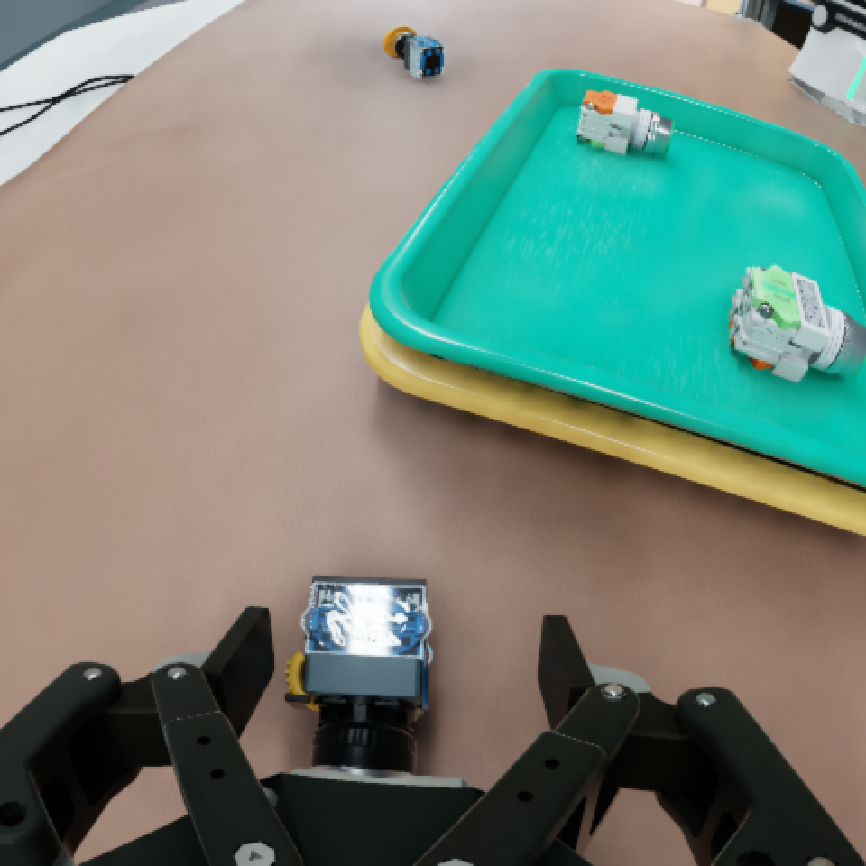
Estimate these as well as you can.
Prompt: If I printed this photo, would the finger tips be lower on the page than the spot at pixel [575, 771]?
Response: No.

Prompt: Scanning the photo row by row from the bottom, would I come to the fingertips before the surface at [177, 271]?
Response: Yes.

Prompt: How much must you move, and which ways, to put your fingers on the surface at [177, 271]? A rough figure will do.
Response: Left 15 cm / up 13 cm / forward 16 cm.

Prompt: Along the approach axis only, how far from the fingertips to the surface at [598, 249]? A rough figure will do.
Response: 12 cm.

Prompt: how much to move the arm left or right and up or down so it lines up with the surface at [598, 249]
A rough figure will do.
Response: Right 9 cm / up 13 cm.

